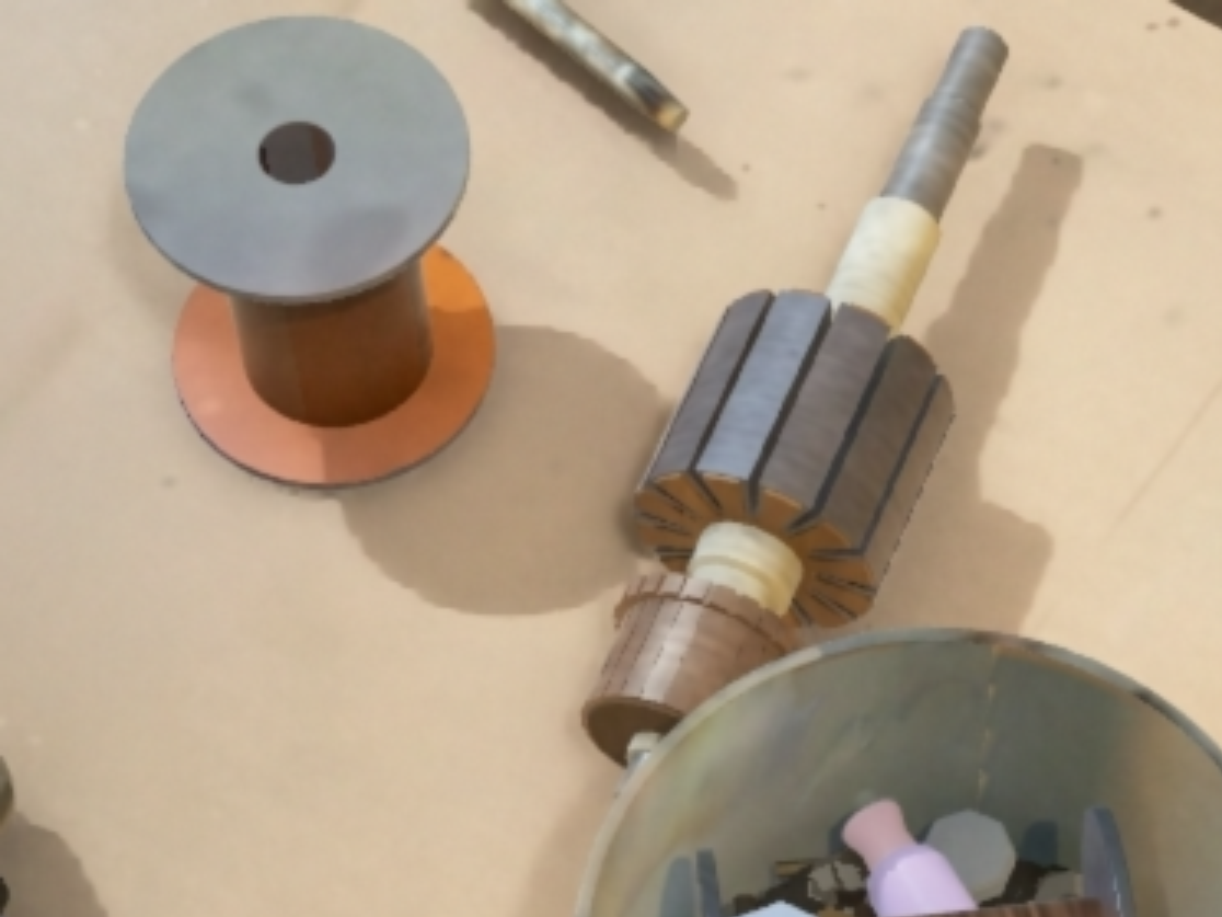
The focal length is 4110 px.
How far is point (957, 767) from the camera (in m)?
0.68
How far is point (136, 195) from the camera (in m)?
0.70
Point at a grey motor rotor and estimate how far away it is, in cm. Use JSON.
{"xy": [757, 468], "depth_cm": 70.6}
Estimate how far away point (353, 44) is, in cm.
71.9
